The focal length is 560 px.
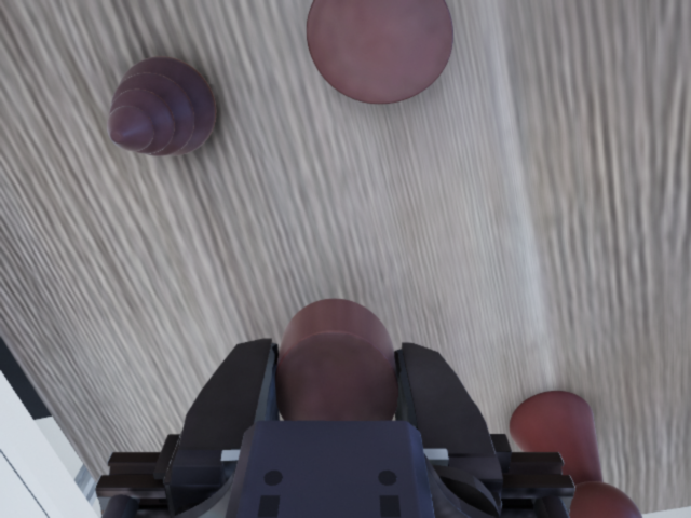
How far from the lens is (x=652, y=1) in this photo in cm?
18.6

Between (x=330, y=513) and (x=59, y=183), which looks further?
(x=59, y=183)

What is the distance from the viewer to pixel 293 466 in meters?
0.081

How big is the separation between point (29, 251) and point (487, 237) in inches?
7.40

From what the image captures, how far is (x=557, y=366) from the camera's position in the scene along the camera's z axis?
252 millimetres

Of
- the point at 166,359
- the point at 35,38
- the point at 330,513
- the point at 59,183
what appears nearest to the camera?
the point at 330,513

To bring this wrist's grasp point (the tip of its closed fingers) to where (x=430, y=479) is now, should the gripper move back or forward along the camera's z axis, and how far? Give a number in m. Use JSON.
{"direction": "back", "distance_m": 0.071}

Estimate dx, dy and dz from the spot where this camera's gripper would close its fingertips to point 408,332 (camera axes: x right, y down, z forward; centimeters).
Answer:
(3.0, 0.0, 8.3)

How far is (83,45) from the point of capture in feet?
0.638

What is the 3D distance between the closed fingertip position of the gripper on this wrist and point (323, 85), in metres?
0.102

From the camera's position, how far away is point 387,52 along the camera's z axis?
0.156m

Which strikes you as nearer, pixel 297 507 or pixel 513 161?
pixel 297 507

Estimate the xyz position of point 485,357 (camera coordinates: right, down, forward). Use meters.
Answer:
(0.063, 0.044, 0.250)

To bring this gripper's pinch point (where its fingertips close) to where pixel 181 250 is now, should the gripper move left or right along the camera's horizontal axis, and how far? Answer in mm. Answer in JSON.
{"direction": "left", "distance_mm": 65}

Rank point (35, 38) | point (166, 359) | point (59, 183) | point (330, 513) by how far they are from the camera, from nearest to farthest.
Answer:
1. point (330, 513)
2. point (35, 38)
3. point (59, 183)
4. point (166, 359)

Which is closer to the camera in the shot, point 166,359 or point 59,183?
point 59,183

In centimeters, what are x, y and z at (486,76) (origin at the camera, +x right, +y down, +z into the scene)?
(5.0, -6.5, 19.7)

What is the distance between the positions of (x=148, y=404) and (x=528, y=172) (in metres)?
0.200

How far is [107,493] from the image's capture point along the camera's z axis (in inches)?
4.62

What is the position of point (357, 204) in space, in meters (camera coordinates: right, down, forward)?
(0.005, -0.021, 0.219)

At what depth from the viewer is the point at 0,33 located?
19.3 centimetres

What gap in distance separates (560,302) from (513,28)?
0.373 ft

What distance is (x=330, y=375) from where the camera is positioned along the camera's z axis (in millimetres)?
146

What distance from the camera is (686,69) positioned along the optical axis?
0.195 meters

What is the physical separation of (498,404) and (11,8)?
0.252 meters

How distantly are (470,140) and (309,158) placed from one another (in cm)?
6.1

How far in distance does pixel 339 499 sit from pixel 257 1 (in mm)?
166
